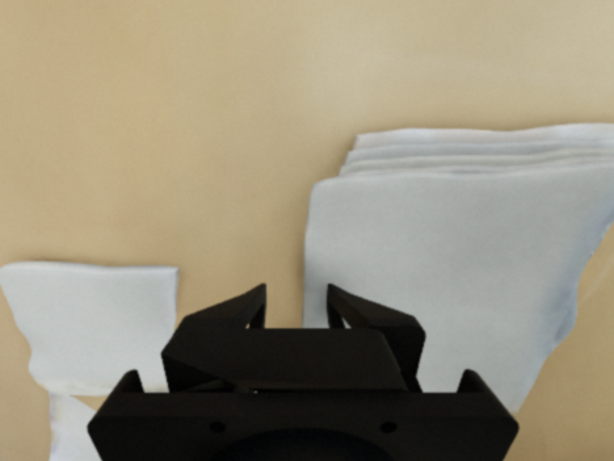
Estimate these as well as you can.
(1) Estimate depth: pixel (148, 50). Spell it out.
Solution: six inches
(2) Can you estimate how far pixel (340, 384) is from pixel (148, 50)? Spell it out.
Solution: eight inches
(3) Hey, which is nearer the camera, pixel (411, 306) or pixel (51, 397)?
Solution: pixel (411, 306)
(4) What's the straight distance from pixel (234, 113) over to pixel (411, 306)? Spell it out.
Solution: seven inches
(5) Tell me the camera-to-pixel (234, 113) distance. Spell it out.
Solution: seven inches
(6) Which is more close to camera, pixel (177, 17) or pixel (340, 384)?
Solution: pixel (340, 384)
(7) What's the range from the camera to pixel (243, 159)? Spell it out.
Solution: seven inches
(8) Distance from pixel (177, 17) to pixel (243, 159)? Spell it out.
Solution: four inches
